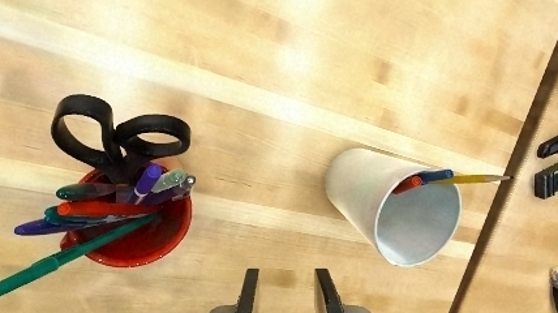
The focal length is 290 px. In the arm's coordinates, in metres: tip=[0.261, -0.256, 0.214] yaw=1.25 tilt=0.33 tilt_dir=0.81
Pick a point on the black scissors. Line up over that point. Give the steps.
Black scissors: pixel (124, 167)
Going straight down, the gripper lands at: (231, 171)
Offset right in the image ≈ -0.087 m
Offset up in the image ≈ 0.046 m
Image right, in the arm's axes = (cos(yaw), sin(yaw)) = (cos(1.25), sin(1.25)) = (0.315, 0.949)
Image up, in the arm's axes = (-sin(yaw), cos(yaw)) = (-0.949, 0.315)
Move = offset right × image right + offset up × image up = -0.087 × (0.315, 0.949) + 0.046 × (-0.949, 0.315) = (-0.071, -0.068) m
New position = tip + move = (0.261, -0.256) + (-0.071, -0.068) = (0.190, -0.324) m
Length of the move = √((-0.071)² + (-0.068)²) = 0.098 m
Lined up before moving (within 0.02 m)? 0.098 ≥ 0.02, so no
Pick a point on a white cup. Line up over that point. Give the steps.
White cup: pixel (368, 180)
Going straight down, the gripper lands at: (231, 171)
Offset right in the image ≈ 0.121 m
Offset up in the image ≈ 0.006 m (measured in the arm's xy plane; from this camera angle, the point appears below the landing spot)
Image right, in the arm's axes = (cos(yaw), sin(yaw)) = (cos(1.25), sin(1.25)) = (0.315, 0.949)
Image up, in the arm's axes = (-sin(yaw), cos(yaw)) = (-0.949, 0.315)
Move = offset right × image right + offset up × image up = 0.121 × (0.315, 0.949) + 0.006 × (-0.949, 0.315) = (0.032, 0.117) m
New position = tip + move = (0.261, -0.256) + (0.032, 0.117) = (0.293, -0.139) m
Length of the move = √(0.032² + 0.117²) = 0.121 m
Lined up before moving (within 0.02 m)? 0.121 ≥ 0.02, so no
